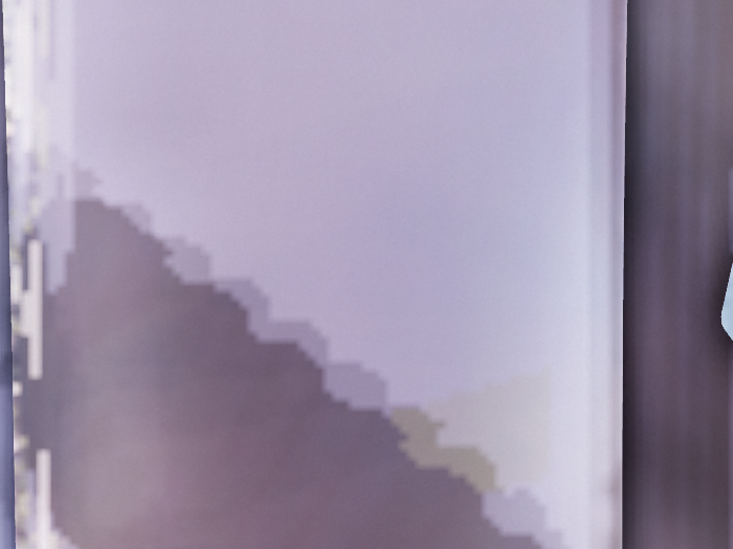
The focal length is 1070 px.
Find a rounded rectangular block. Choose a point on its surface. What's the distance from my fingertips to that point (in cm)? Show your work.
Where the fingertips would meet: at (289, 207), depth ≈ 8.4 cm
Rounded rectangular block: at (361, 157), depth ≈ 8.9 cm
Forward = object depth - fingertip depth = 8.9 - 8.4 = 0.5 cm
Right of the fingertips ≈ 0.6 cm
Down from the fingertips ≈ -0.5 cm
Total distance = sqrt(forward^2 + right^2 + down^2) = sqrt(0.5^2 + 0.6^2 + (-0.5)^2) = 0.9 cm
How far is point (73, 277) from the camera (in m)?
0.09
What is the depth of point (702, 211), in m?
0.10
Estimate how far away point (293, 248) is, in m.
0.09
